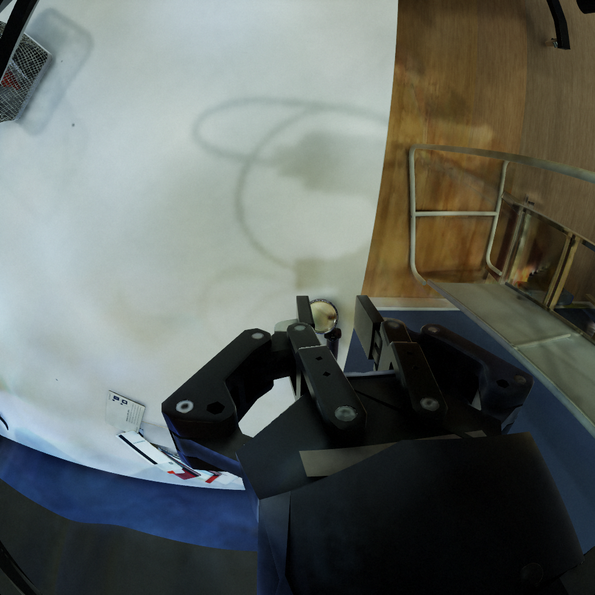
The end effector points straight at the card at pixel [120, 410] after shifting twenty-five centimetres left and eighteen centimetres down.
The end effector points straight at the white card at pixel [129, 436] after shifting twenty-six centimetres left and twenty-five centimetres down.
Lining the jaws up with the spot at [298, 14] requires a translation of two centimetres left and twenty-one centimetres up.
